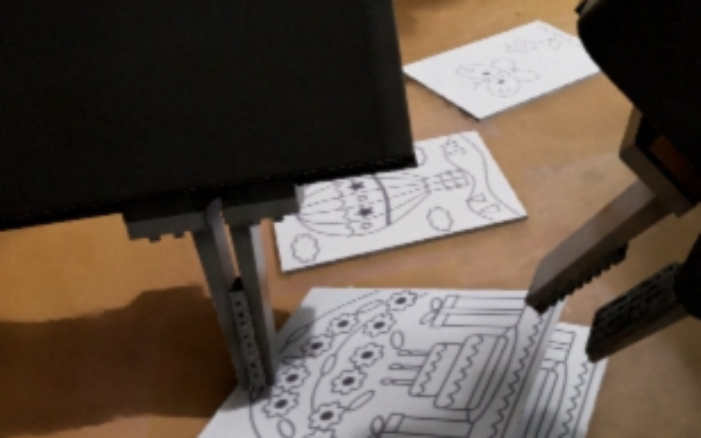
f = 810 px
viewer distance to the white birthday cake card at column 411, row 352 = 317 mm
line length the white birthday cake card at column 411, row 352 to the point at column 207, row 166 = 100 mm
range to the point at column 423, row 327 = 327 mm
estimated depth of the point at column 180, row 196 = 300 mm
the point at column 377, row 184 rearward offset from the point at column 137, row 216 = 141 mm
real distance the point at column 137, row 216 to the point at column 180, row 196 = 16 mm
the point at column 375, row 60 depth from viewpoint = 286 mm
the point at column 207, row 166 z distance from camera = 295 mm
